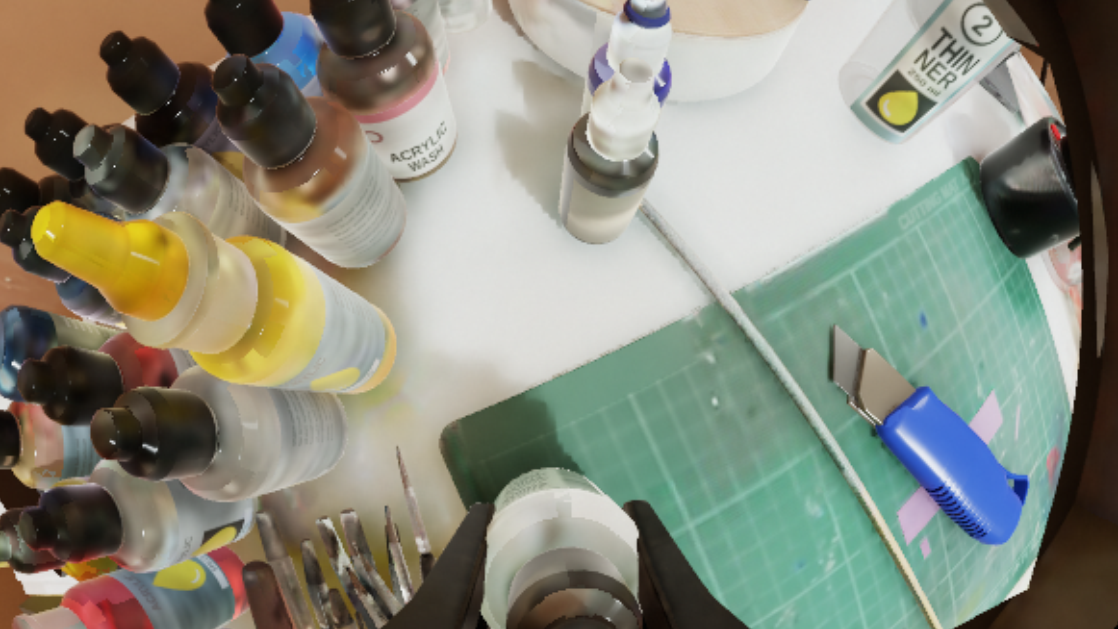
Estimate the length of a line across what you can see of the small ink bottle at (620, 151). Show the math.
True size ≈ 2.3 cm
Opposite edges: (567, 143), (657, 158)
Size in the image = √((657 - 567)² + (158 - 143)²) = 91 px
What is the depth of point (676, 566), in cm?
6.7
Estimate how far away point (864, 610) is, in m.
0.117
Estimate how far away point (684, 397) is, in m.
0.141
